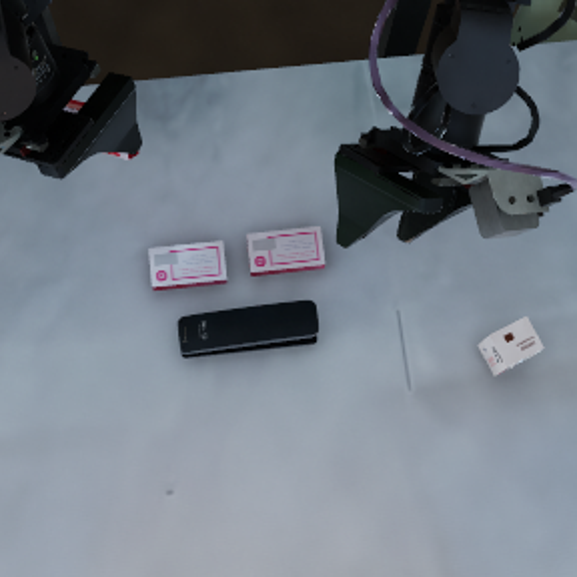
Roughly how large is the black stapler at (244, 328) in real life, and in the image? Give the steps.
Physical size ~ 12.2 cm
Endpoints: (178, 336), (318, 321)
Size in pixels = sqrt((318 - 178)**2 + (336 - 321)**2) = 141 px
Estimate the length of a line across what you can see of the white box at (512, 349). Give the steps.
Physical size ~ 3.2 cm
Endpoints: (501, 328), (519, 362)
Size in pixels = sqrt((519 - 501)**2 + (362 - 328)**2) = 38 px
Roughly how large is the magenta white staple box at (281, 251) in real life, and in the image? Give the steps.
Physical size ~ 6.6 cm
Endpoints: (248, 255), (322, 247)
Size in pixels = sqrt((322 - 248)**2 + (255 - 247)**2) = 74 px
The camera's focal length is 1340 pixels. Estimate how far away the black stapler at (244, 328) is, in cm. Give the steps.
Depth = focal length * physical size / size in pixels = 1340 * 12.2 / 141 = 115.9 cm
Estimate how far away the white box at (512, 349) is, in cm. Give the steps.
Depth = focal length * physical size / size in pixels = 1340 * 3.2 / 38 = 112.8 cm
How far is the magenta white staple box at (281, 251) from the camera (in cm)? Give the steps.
Depth = focal length * physical size / size in pixels = 1340 * 6.6 / 74 = 119.5 cm
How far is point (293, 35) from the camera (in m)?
1.893
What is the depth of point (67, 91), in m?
1.001
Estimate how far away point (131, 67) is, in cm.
187.7
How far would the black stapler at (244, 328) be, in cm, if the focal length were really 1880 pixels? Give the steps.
Depth = focal length * physical size / size in pixels = 1880 * 12.2 / 141 = 162.7 cm
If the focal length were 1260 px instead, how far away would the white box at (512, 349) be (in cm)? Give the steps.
Depth = focal length * physical size / size in pixels = 1260 * 3.2 / 38 = 106.1 cm
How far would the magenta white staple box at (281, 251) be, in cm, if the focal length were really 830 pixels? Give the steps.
Depth = focal length * physical size / size in pixels = 830 * 6.6 / 74 = 74.0 cm
